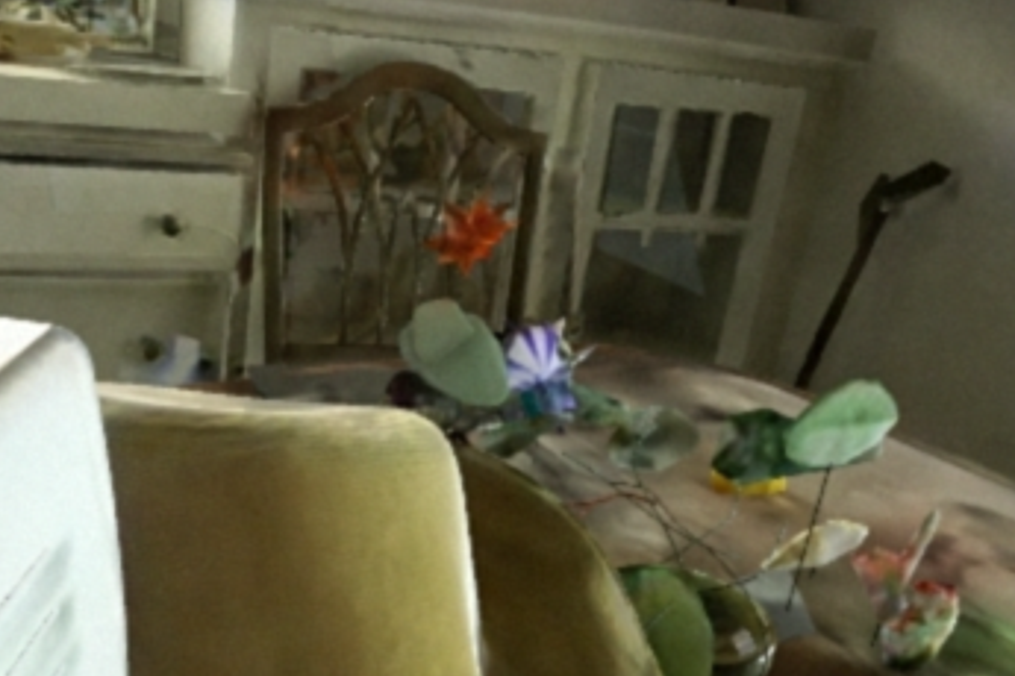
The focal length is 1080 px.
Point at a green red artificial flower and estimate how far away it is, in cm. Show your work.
Position in the image: (910, 645)
Endpoints: (891, 669), (948, 585)
Span in the image = √((948 - 891)² + (669 - 585)²) = 102 px
Actual span ≈ 4.5 cm
Distance from the camera = focal length × actual span / span in the image = 1080 × 4.5 / 102 = 47.6 cm
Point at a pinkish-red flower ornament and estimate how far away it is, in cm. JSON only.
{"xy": [869, 565], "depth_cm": 48.1}
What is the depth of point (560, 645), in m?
0.399
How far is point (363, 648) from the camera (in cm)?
28.6
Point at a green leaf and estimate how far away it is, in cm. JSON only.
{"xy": [789, 442], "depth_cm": 48.1}
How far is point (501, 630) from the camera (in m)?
0.413
